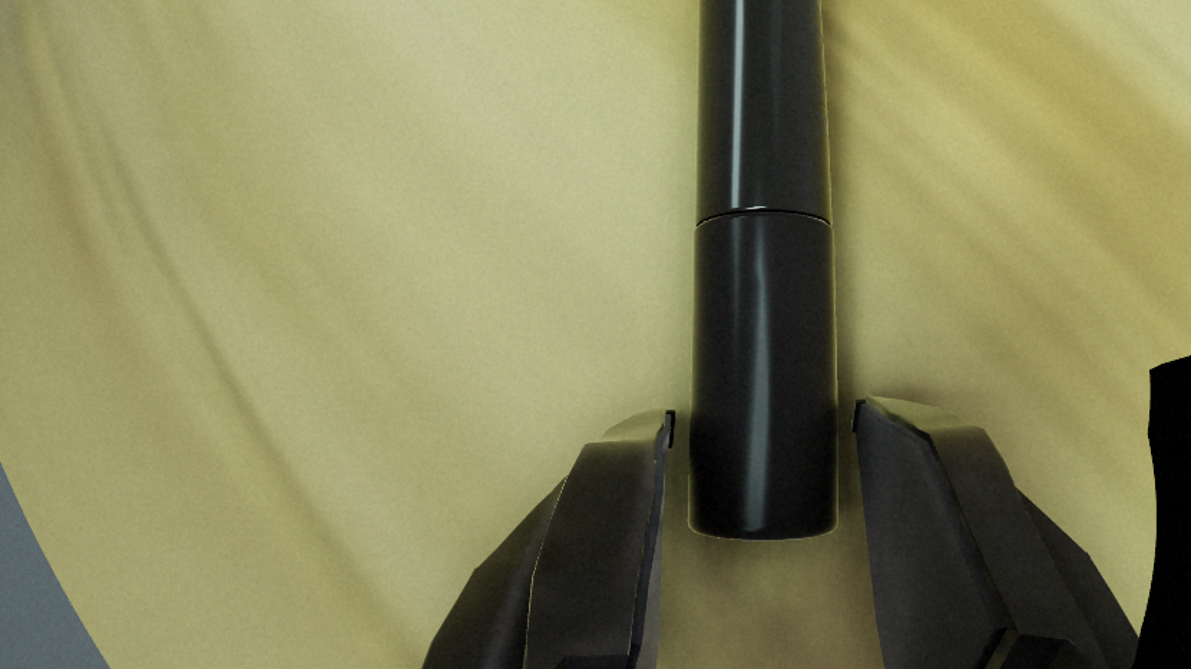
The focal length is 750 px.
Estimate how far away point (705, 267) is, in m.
0.09
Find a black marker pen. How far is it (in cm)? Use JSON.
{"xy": [786, 89], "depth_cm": 9.3}
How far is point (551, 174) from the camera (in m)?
0.11
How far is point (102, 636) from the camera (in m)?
0.09
